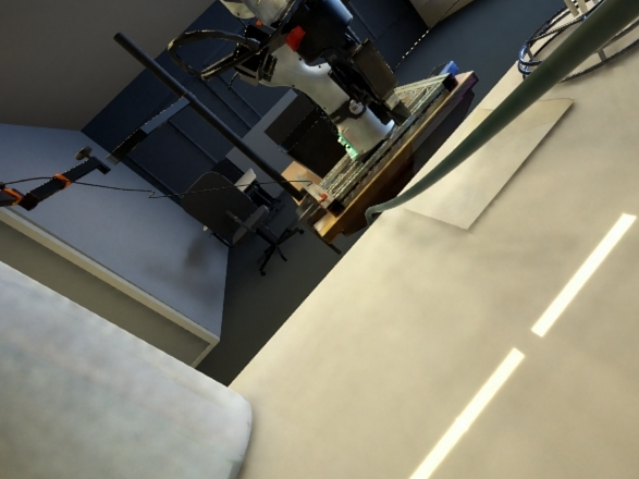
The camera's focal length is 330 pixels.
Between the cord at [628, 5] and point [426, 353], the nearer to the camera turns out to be the cord at [628, 5].
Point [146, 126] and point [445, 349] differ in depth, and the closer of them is point [445, 349].
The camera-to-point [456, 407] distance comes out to 21.7 cm.
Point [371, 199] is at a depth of 87.5 cm.
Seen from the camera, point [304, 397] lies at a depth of 34.8 cm.
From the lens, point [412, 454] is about 22.3 cm away.
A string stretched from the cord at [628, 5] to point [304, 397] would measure 36.2 cm.
